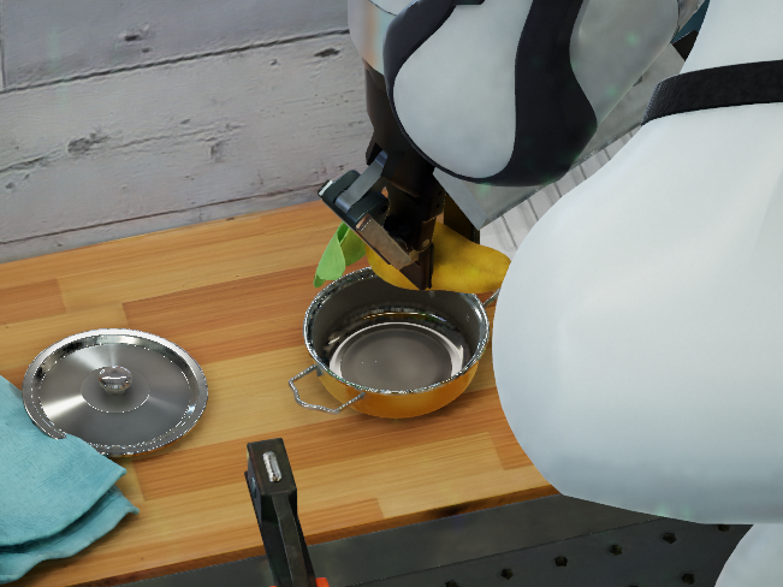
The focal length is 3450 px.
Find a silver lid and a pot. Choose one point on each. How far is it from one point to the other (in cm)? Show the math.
Silver lid: pixel (137, 403), depth: about 183.3 cm
Pot: pixel (419, 361), depth: about 186.1 cm
Difference in the image plane: about 15.2 cm
Depth difference = 186.1 - 183.3 = 2.8 cm
Total distance = sqrt(difference in the image plane^2 + depth difference^2) = sqrt(15.2^2 + 2.8^2) = 15.5 cm
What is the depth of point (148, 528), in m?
1.78
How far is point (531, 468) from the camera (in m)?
1.80
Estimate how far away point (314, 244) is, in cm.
193.1
